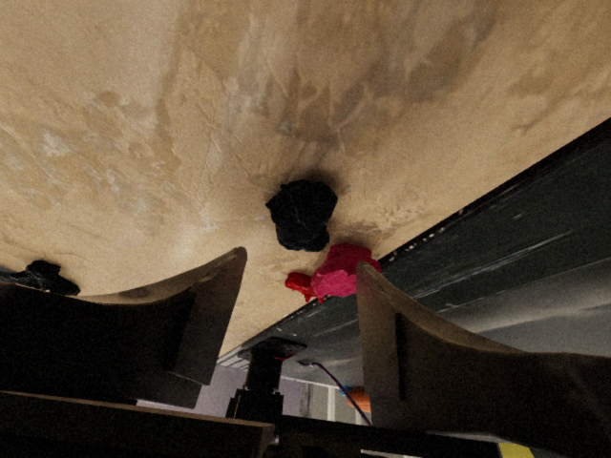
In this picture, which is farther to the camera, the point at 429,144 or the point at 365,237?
the point at 365,237

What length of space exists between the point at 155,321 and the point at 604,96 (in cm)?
19.0

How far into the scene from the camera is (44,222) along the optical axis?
0.212 m

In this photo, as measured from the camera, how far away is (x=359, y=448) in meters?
0.062

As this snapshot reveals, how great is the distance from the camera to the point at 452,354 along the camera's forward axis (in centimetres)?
5.5

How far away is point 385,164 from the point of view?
135 mm

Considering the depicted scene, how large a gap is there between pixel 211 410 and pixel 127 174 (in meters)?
0.689

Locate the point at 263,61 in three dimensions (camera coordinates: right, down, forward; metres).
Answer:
(-0.018, -0.071, 0.102)

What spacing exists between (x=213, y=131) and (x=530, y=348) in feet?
1.512

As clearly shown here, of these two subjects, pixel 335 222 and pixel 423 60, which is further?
pixel 335 222

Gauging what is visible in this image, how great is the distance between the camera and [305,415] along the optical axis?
702 mm

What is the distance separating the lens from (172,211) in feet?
0.603

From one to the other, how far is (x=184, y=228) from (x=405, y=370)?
0.186m

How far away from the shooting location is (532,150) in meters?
0.121

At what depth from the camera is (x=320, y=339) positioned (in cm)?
38.2

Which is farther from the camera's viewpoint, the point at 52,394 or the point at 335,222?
the point at 335,222

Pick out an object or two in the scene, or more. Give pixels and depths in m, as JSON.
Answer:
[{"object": "black crumpled scrap", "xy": [292, 214], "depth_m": 0.147}]

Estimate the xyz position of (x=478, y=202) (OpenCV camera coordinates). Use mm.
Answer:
(107, -16, 148)
